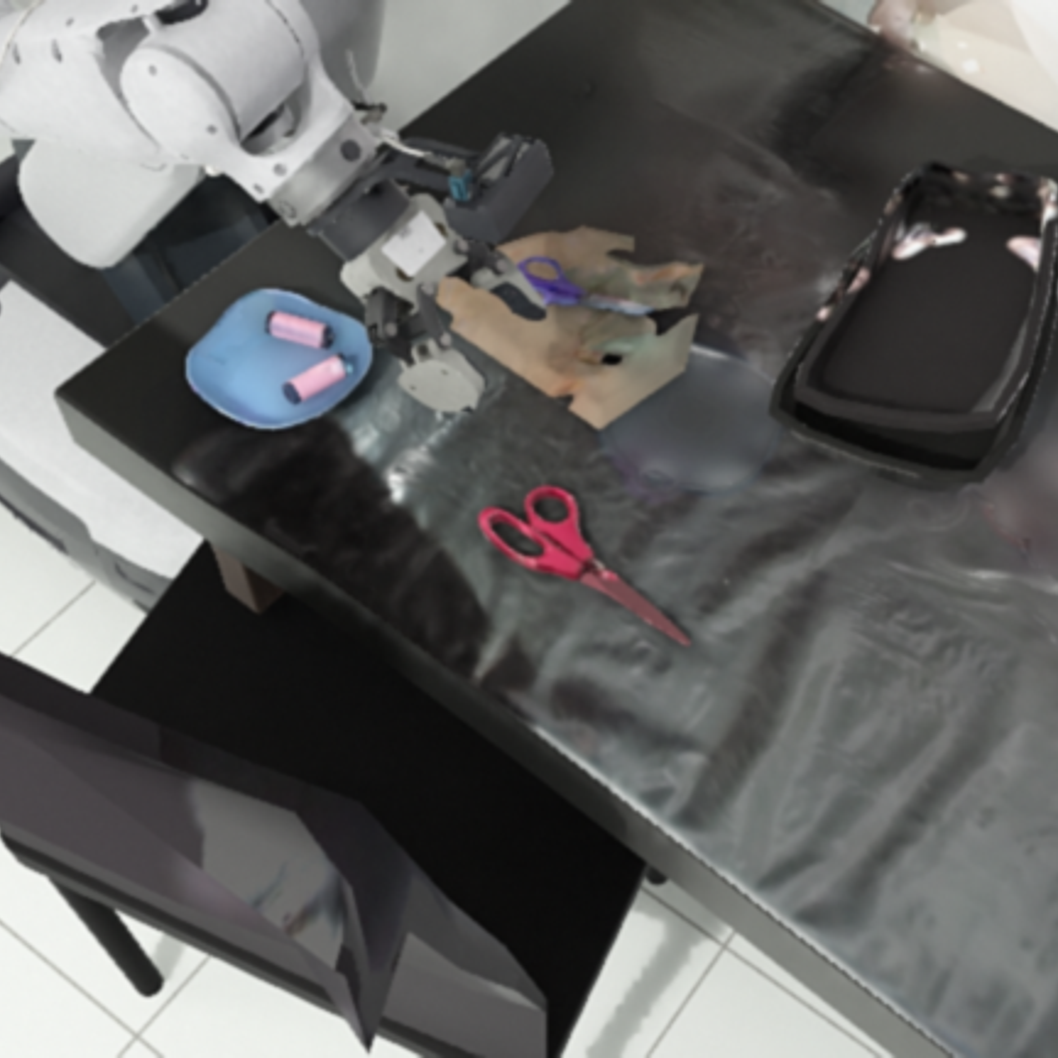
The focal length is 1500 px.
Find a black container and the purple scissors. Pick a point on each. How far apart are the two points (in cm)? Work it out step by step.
Black container: at (953, 388), depth ≈ 110.1 cm
Purple scissors: at (559, 285), depth ≈ 121.0 cm
Offset in the image plane ≈ 31.3 cm
Depth offset = 121.0 - 110.1 = 10.9 cm
Total distance = sqrt(offset in the image plane^2 + depth offset^2) = sqrt(31.3^2 + 10.9^2) = 33.1 cm
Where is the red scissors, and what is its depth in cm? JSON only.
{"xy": [569, 540], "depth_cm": 108.0}
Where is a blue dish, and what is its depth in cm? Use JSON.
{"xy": [228, 361], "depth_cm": 115.4}
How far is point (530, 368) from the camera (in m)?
1.169
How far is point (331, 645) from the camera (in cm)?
137.9
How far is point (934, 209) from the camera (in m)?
1.233
